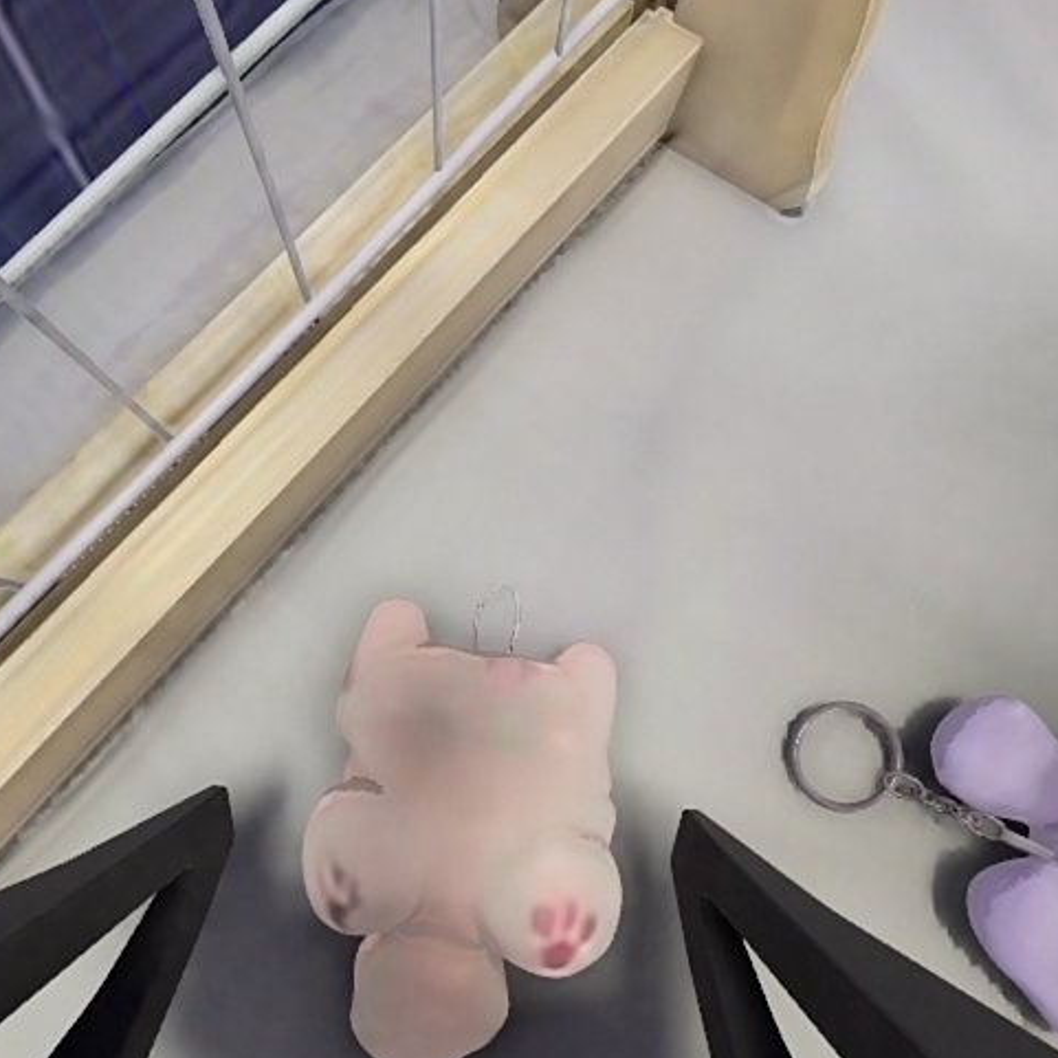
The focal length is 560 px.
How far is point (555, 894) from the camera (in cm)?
11.2
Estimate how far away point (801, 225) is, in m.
0.19
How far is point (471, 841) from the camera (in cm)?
12.0
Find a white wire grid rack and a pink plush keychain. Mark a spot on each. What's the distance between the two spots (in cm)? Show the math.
White wire grid rack: at (284, 405), depth ≈ 14.5 cm
Pink plush keychain: at (502, 819), depth ≈ 12.1 cm
Offset across the image ≈ 11.3 cm
Depth offset = 14.5 − 12.1 = 2.4 cm
Distance = √(offset across the image² + depth offset²) = √(11.3² + 2.4²) = 11.6 cm
